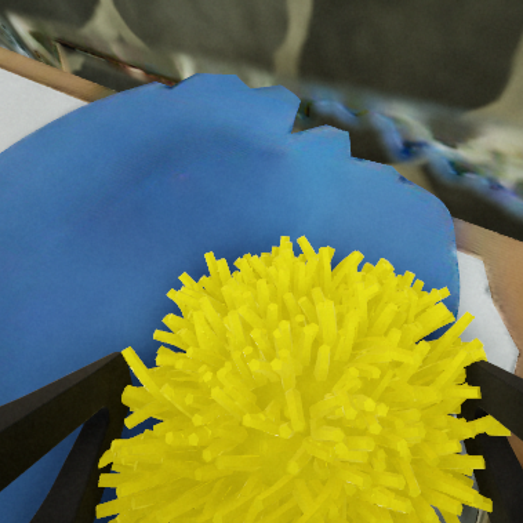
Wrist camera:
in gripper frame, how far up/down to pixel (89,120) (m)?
The up/down offset of pixel (89,120) from the tool axis, in the gripper frame, is 0.053 m up.
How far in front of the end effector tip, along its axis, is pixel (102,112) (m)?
Along the gripper's pointing direction, pixel (102,112) lies ahead of the fingertips by 0.121 m.
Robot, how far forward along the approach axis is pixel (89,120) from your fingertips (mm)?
Moving straight along its axis, the tool tip reaches the level of pixel (89,120) after 116 mm.
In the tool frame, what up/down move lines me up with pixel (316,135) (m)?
The up/down move of the end effector in its own frame that lines it up with pixel (316,135) is 0.048 m up.
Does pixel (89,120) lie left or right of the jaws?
Aligning the TCP with pixel (89,120) requires a shift to the left.
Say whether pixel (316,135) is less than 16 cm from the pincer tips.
yes
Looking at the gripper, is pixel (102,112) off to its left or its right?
From the hand's current position, pixel (102,112) is to the left.
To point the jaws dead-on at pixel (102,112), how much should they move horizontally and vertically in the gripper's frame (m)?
The sideways and vertical offset from the gripper's axis to pixel (102,112) is 0.090 m left and 0.056 m up.
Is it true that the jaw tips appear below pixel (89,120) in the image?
Yes.
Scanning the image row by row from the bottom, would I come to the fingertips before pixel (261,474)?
No.
